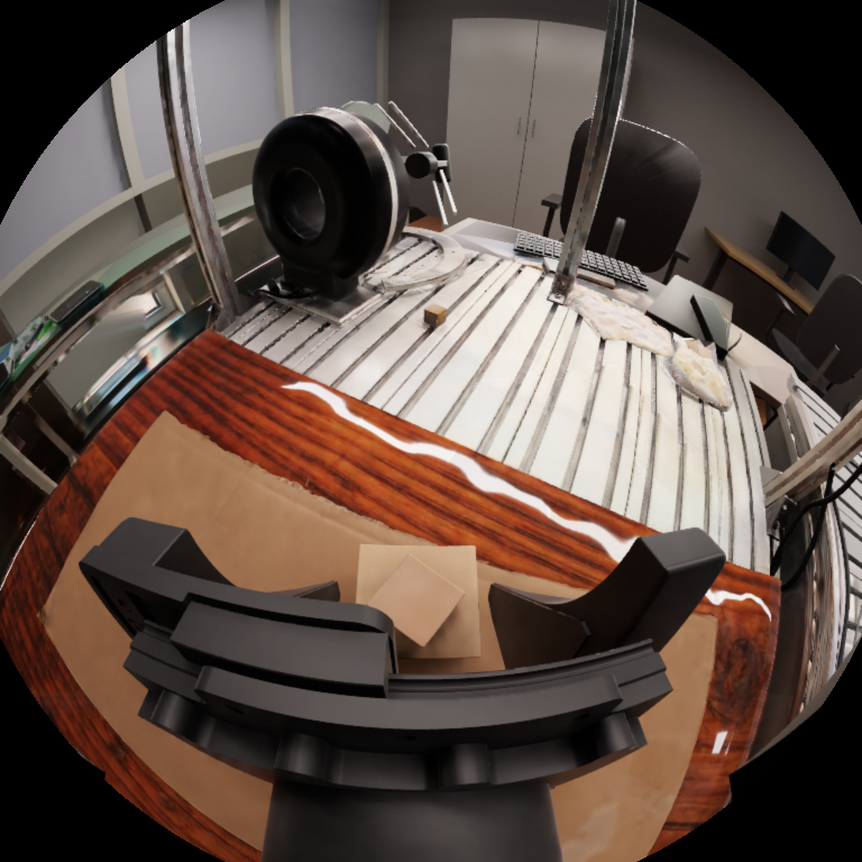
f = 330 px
tool tip to the point at column 355, row 419 along axis - 6.7 in
tool tip to the point at column 606, row 572 along axis - 1.7 in
tool tip to the point at column 383, row 411 along axis - 7.1 in
sideways and up-down end effector shift to the point at column 383, row 411 - 1.2 in to the left; 1.1 in up
tool-frame up/down offset to the point at column 355, row 419 - 1.0 in up
required lateral move for the point at column 606, row 572 - right
sideways alignment to the point at column 355, row 419 - 2.2 in to the left
